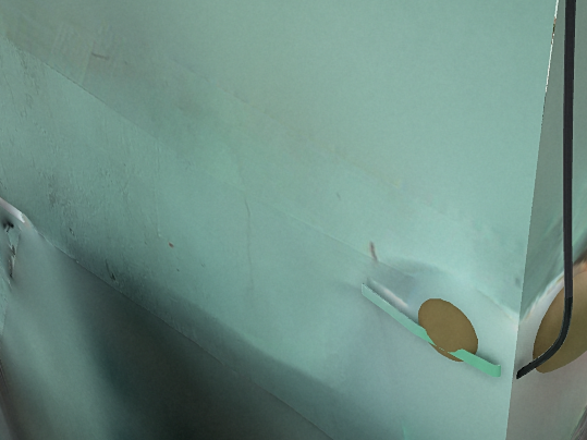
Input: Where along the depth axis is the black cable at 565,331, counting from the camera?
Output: 47.7 centimeters.
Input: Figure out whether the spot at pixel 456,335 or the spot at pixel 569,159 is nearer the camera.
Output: The spot at pixel 569,159.
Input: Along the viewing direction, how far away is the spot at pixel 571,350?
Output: 54.2 centimeters.
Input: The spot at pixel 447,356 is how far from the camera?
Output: 55.6 centimeters.
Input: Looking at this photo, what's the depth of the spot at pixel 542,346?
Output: 52.8 centimeters.
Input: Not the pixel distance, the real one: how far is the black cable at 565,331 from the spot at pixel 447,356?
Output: 10.5 centimeters.
